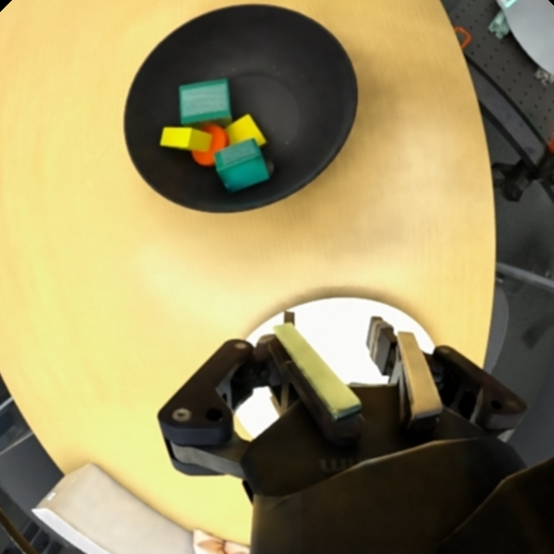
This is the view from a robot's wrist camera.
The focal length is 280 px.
Measure the gap from the fingertips to the green block @ 196,111. A rough figure will do.
~20 centimetres
gripper cam: up or down to line up with the yellow block @ 198,143?
up
Do I correct left or right to get aligned with the yellow block @ 198,143?
left
For the surface at 158,331, what's the left/right correction for the gripper? A rough figure will do.
17 centimetres left
Estimate the left/right move needed to align the gripper with the surface at 144,348. A rough figure will do.
20 centimetres left
How far should the hand move laterally to line up with the surface at 273,84? A rough figure will do.
4 centimetres left
